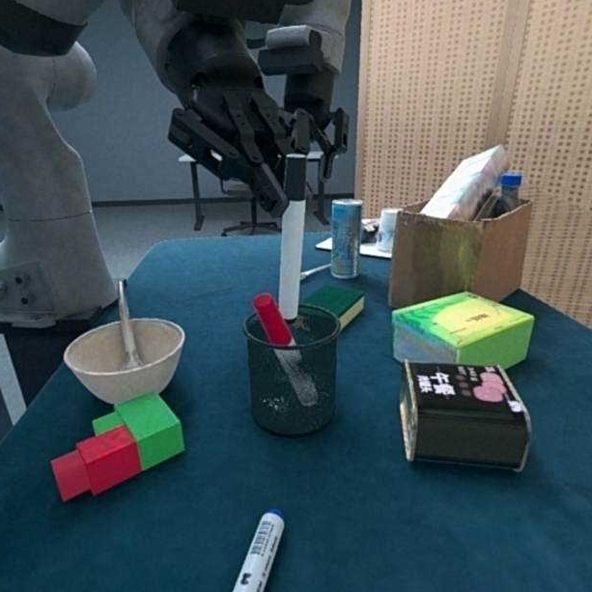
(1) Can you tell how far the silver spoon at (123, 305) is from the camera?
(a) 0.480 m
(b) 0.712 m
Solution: (a)
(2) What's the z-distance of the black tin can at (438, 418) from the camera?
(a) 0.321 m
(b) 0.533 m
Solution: (a)
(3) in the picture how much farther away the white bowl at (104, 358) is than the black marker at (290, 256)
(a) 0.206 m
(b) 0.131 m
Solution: (b)
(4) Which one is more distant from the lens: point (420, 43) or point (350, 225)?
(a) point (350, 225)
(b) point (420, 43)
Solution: (b)
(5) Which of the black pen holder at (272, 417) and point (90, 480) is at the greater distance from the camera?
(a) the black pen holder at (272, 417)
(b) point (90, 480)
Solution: (a)
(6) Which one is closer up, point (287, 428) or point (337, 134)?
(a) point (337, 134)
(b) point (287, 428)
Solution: (b)
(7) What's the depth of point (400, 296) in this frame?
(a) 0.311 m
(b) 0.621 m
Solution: (b)
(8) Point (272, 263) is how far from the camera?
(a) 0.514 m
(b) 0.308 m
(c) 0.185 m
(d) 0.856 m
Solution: (d)
